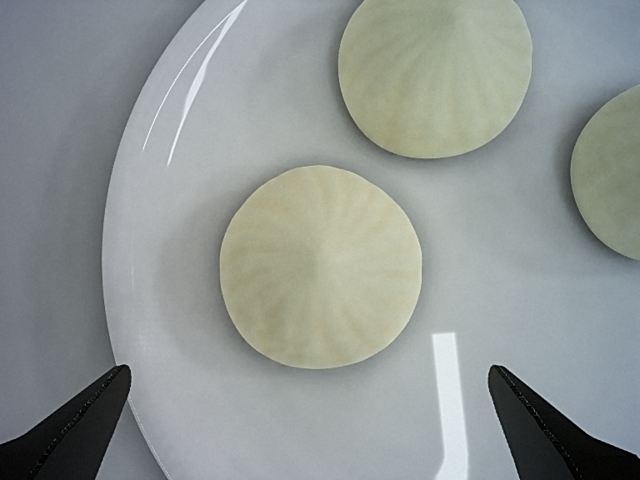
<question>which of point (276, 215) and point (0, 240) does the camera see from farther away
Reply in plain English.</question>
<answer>I think point (0, 240).</answer>
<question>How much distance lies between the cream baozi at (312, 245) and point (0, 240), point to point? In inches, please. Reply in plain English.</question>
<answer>Approximately 6.1 inches.</answer>
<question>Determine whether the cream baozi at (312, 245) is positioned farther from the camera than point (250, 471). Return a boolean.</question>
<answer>False</answer>
